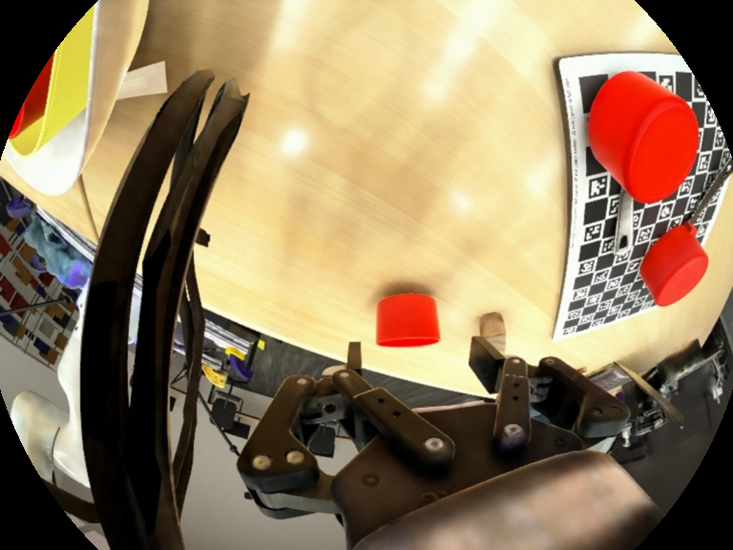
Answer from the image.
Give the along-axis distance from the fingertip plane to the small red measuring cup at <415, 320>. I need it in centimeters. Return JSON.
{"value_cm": 2.6}
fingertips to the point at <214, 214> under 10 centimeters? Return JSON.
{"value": false}
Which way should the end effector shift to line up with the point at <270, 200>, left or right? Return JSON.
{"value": "left"}
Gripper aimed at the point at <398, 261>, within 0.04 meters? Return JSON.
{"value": false}
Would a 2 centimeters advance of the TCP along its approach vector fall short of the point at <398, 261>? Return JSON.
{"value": true}
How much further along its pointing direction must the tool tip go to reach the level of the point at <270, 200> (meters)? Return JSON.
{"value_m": 0.012}
